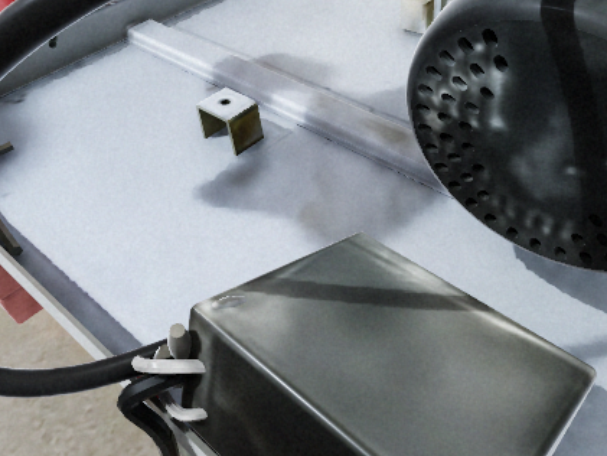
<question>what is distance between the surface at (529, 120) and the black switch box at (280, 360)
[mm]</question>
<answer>about 93 millimetres</answer>
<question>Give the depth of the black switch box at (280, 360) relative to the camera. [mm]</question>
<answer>about 129 millimetres</answer>
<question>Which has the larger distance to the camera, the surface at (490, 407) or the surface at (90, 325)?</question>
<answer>the surface at (90, 325)</answer>
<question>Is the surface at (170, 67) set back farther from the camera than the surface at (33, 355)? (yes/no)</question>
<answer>no</answer>
